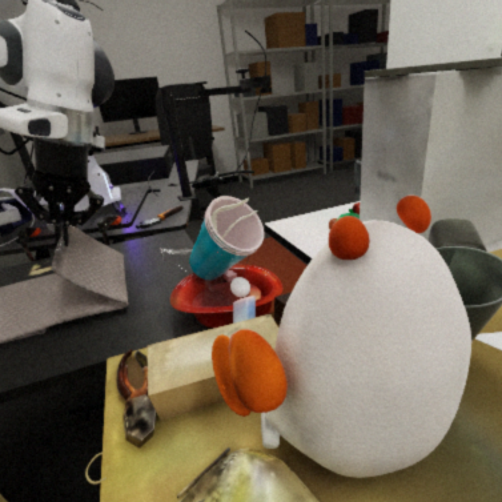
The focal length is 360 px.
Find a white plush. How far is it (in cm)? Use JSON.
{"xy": [360, 332], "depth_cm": 24.2}
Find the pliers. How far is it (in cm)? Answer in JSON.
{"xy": [140, 429], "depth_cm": 36.6}
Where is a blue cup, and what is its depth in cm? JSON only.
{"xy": [223, 220], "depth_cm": 57.8}
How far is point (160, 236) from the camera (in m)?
0.956
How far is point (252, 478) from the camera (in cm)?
29.9
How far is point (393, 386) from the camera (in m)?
0.242
